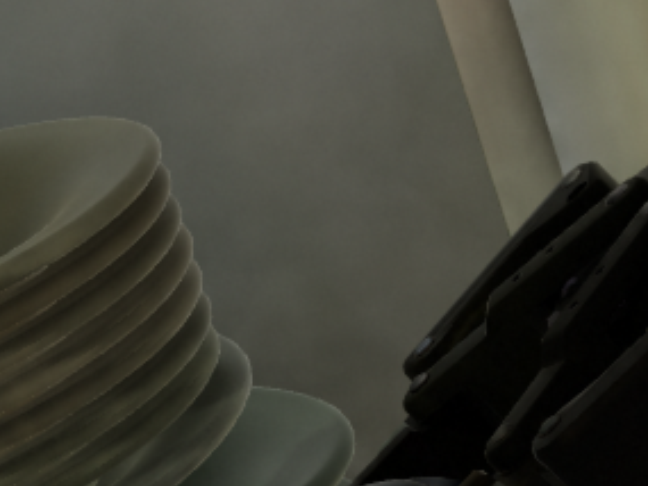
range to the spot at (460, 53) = 135 cm
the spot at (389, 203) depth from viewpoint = 139 cm
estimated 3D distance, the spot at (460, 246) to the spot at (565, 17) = 9 cm
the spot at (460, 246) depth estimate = 139 cm
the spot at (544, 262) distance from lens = 115 cm
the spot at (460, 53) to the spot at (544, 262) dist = 21 cm
